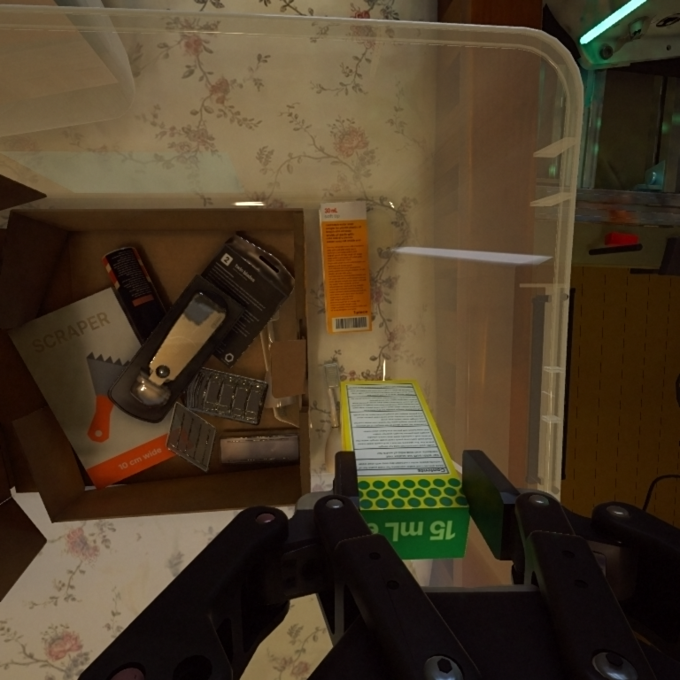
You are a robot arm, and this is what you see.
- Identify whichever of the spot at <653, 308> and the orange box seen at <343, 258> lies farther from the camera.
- The spot at <653, 308>.
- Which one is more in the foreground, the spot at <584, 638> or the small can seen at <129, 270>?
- The spot at <584, 638>.
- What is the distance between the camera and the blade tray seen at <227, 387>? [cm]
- 45.8 centimetres.
